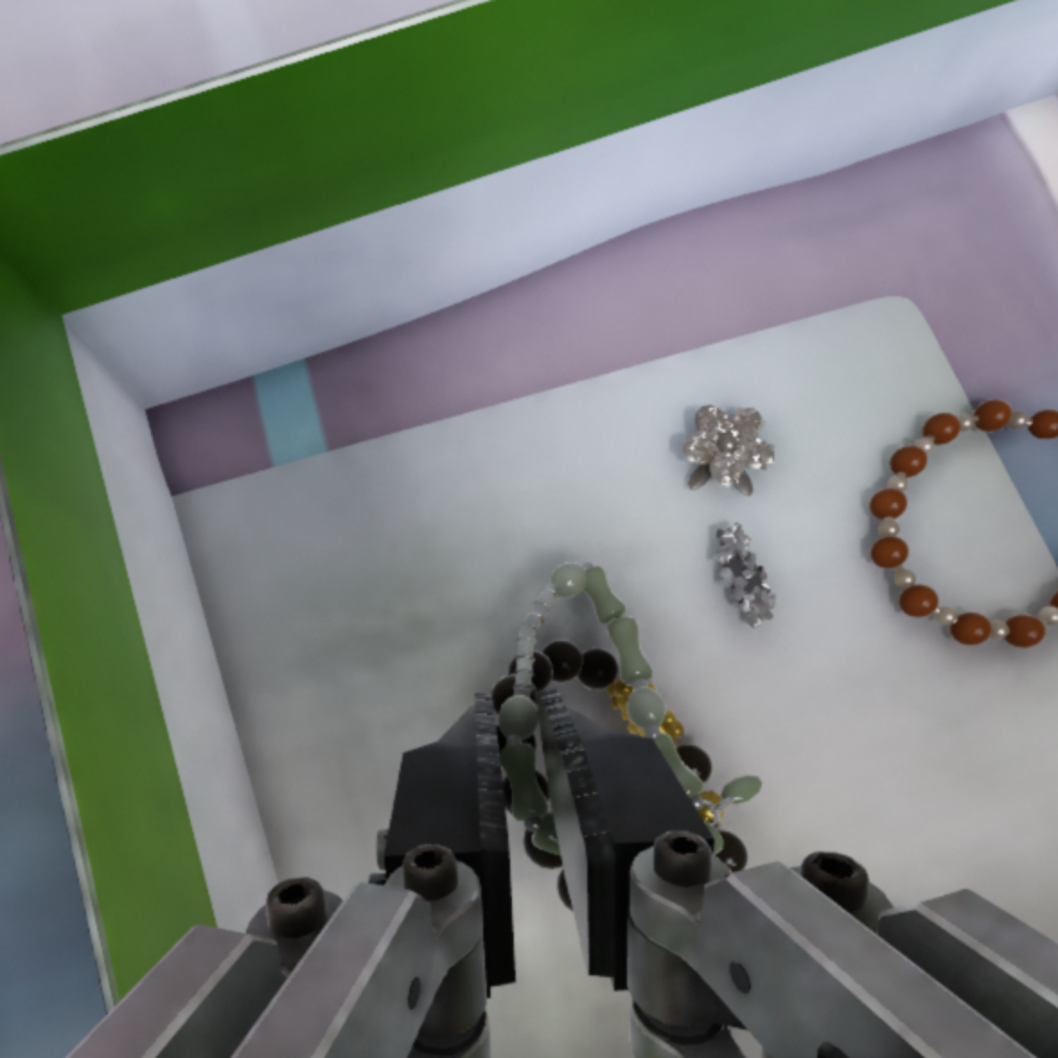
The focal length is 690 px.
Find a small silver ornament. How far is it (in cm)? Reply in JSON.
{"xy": [744, 593], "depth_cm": 15.8}
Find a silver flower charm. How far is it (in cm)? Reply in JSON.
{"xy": [731, 439], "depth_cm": 16.4}
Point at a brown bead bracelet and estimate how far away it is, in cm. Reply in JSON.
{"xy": [900, 466], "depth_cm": 16.3}
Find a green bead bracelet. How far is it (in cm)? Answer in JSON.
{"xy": [586, 577], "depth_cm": 14.6}
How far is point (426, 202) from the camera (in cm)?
14.8
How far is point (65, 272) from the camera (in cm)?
13.5
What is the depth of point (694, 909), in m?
0.063
